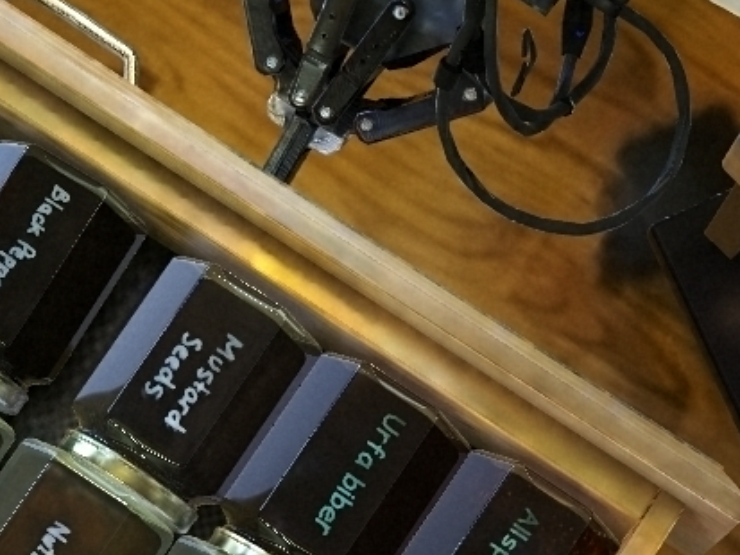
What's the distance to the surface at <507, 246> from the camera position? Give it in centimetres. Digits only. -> 225
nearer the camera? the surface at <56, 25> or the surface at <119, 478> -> surface at <119, 478>
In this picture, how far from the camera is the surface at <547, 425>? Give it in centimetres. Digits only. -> 137
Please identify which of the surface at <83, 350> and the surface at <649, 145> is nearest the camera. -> surface at <83, 350>
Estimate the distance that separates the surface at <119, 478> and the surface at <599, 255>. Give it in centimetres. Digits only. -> 92
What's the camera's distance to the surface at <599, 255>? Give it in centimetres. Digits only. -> 225
